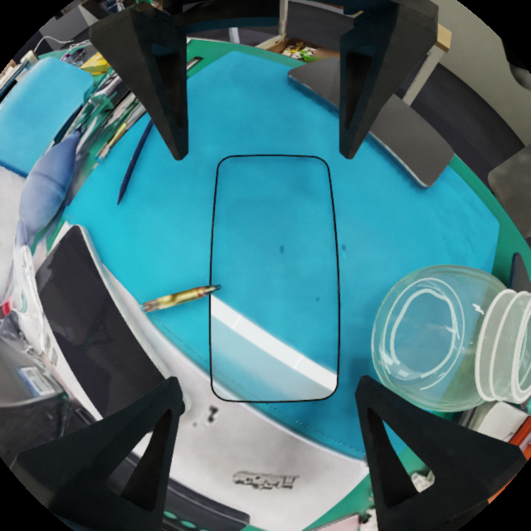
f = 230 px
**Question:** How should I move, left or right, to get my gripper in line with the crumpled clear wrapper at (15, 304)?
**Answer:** I'd say left.

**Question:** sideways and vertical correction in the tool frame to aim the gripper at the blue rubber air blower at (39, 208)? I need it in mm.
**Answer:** The gripper should go 174 mm to the left and 88 mm up.

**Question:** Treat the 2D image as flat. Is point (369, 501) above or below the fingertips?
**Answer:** In the 2D image, point (369, 501) is below the fingertips.

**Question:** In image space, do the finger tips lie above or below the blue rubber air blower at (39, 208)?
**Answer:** In the picture, the finger tips are below the blue rubber air blower at (39, 208).

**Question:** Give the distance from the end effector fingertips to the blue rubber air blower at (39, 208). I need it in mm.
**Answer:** My estimate: 200 mm.

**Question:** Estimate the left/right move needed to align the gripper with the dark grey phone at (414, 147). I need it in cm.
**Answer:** Should be 11.1 cm to the right.

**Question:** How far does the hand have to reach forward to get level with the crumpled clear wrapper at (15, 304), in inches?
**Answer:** 1.2 in in the pointing direction.

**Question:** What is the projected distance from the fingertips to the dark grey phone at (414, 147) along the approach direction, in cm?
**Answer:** Approximately 8.5 cm.

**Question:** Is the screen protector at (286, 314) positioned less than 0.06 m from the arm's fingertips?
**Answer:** yes

